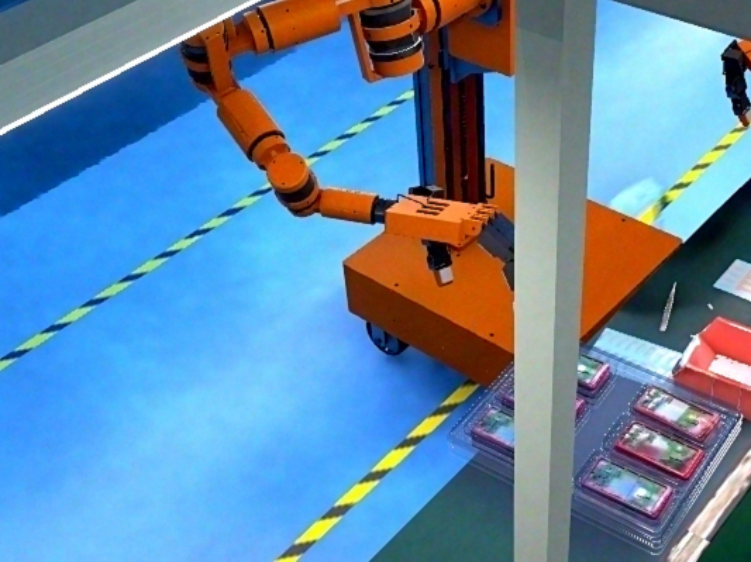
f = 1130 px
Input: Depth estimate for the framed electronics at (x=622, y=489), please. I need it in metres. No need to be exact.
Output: about 1.7 meters
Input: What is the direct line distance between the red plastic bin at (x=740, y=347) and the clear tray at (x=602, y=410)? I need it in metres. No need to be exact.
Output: about 0.3 meters
